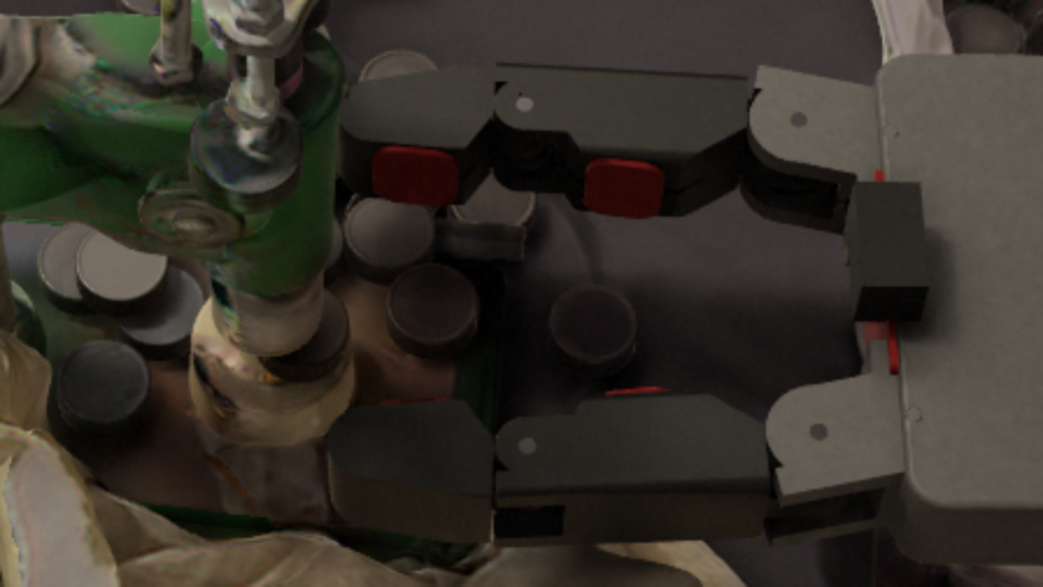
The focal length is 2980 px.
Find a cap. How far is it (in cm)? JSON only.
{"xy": [84, 387], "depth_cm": 104.8}
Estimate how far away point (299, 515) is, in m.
1.040
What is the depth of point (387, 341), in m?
1.079
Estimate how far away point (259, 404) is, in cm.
103.1
